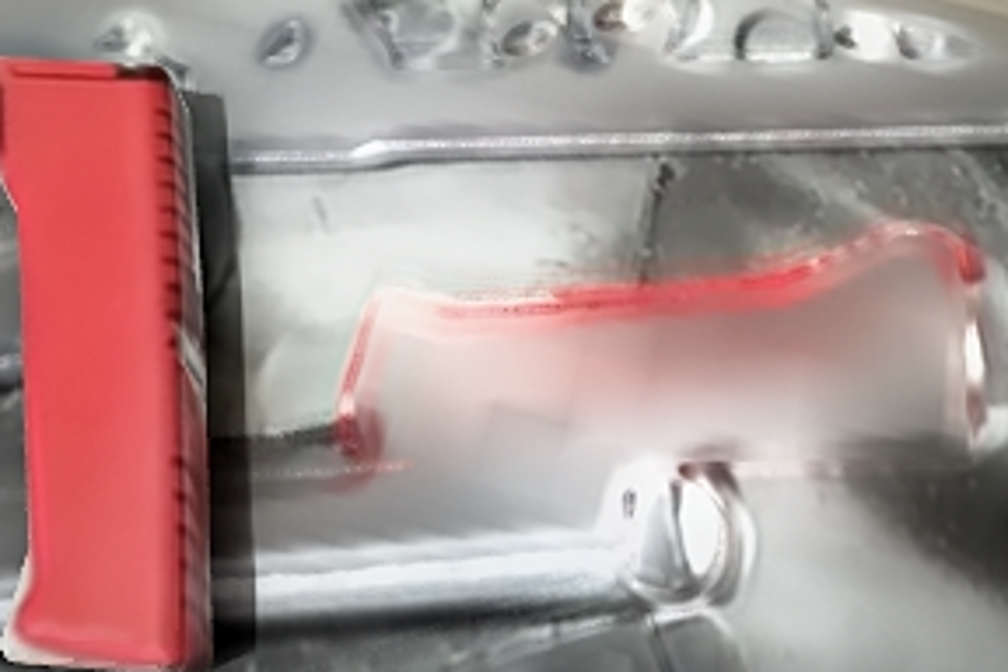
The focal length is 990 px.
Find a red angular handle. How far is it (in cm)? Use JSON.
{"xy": [85, 435], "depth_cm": 16.5}
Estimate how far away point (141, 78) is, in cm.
19.8
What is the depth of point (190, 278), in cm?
19.0
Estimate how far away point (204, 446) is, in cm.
18.2
